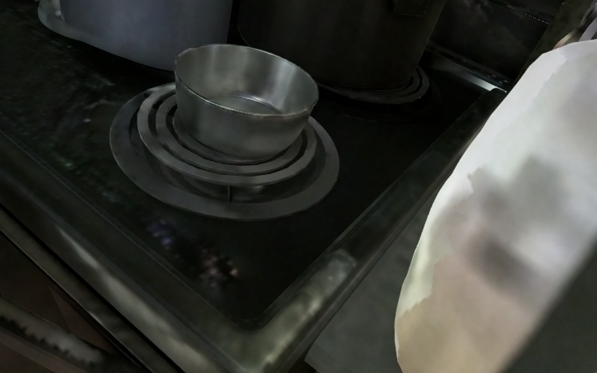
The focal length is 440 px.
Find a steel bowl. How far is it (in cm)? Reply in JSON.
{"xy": [209, 81], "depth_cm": 38.0}
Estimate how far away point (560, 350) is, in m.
0.193
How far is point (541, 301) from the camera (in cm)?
19.2
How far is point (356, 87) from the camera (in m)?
0.467
